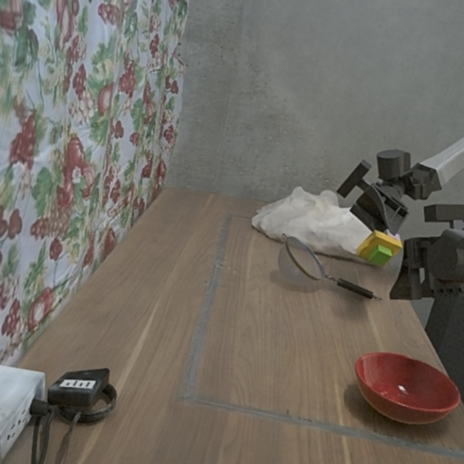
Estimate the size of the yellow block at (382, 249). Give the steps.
Physical size ~ 6.7 cm
Edges: (363, 241), (393, 255)
Size in pixels = sqrt((393 - 363)**2 + (255 - 241)**2) = 33 px
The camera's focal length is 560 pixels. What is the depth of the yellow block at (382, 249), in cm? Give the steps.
Depth = focal length * physical size / size in pixels = 560 * 6.7 / 33 = 113.7 cm
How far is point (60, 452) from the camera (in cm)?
70.5
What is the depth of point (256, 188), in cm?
200.7
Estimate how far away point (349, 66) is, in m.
1.827
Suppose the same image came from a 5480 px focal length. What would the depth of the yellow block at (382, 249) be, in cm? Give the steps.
Depth = focal length * physical size / size in pixels = 5480 * 6.7 / 33 = 1112.6 cm
